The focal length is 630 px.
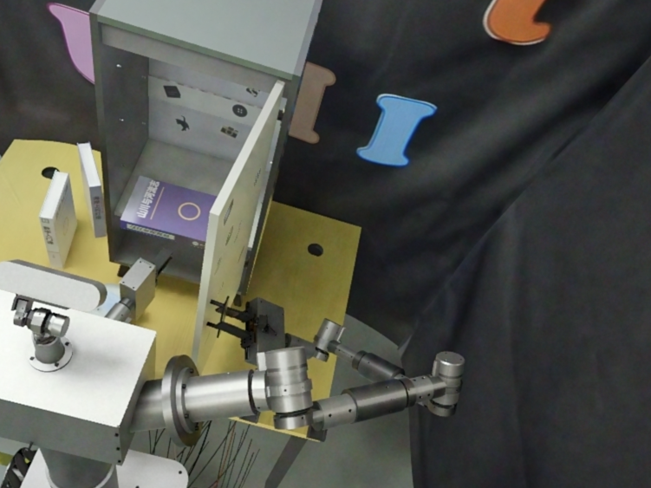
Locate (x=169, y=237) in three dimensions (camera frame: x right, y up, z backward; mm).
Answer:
(-407, 17, -1669)

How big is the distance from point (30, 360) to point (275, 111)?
63.5 centimetres

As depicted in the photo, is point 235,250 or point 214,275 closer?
point 214,275

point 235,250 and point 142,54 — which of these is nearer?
point 142,54

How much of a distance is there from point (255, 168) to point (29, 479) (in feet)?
4.544

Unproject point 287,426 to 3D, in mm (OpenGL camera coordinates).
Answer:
(-67, -319, -1092)

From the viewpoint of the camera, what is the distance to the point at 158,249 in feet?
6.221

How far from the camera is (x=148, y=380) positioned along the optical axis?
1.162m

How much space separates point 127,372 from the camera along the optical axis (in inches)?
41.93

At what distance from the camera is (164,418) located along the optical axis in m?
1.076

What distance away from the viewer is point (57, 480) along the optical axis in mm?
1446

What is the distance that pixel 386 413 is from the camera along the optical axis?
3.924 ft

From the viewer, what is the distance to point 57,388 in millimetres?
1024

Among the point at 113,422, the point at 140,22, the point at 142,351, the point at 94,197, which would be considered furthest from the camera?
the point at 94,197

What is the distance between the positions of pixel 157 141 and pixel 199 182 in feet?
0.611

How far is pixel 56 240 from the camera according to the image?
1.821m

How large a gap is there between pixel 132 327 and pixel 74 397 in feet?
0.495
